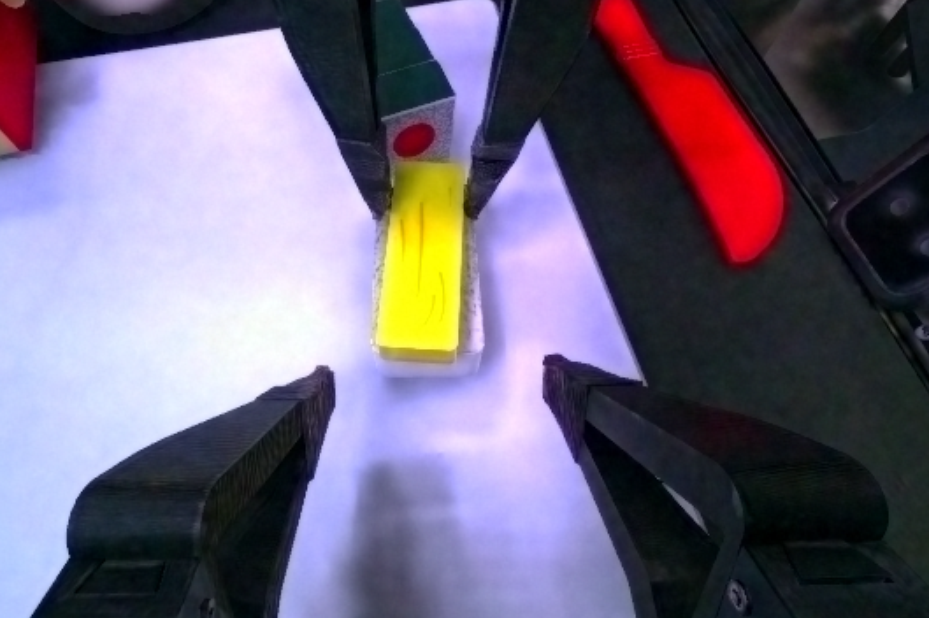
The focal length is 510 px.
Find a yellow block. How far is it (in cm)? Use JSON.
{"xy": [413, 215], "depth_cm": 17.6}
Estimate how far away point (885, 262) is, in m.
0.192
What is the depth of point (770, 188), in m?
0.225
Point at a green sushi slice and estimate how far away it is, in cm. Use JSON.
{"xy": [392, 57], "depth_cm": 21.2}
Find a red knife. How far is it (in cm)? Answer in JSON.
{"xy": [747, 202], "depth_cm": 22.2}
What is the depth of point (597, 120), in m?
0.253
